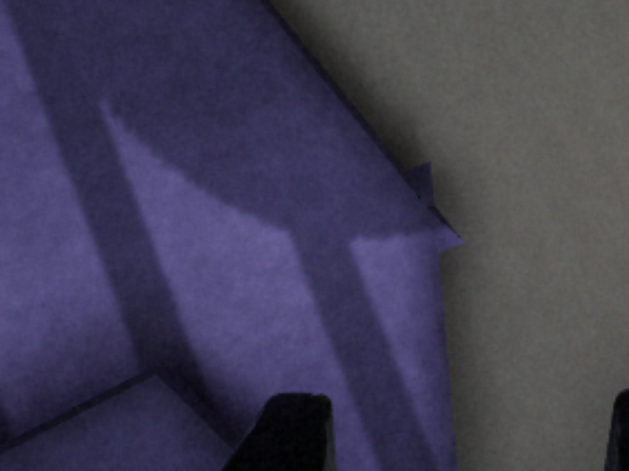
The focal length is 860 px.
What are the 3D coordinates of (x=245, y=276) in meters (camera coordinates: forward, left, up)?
(0.123, 0.009, -0.006)

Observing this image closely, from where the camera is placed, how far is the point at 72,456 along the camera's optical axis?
120 mm

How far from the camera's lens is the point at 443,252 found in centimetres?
12.4

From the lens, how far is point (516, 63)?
0.124 metres

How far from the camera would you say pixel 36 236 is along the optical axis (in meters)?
0.127

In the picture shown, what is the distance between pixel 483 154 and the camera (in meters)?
0.124

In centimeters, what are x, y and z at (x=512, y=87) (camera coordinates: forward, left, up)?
(12.4, -2.9, 2.2)

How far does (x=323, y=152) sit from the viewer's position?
0.400 feet

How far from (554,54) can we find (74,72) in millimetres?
69

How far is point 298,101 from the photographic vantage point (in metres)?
0.123

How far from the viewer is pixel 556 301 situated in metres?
0.122

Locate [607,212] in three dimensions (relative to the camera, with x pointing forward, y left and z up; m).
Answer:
(0.121, -0.043, 0.003)

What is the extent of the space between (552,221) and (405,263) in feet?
0.075

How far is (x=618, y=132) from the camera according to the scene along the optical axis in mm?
121
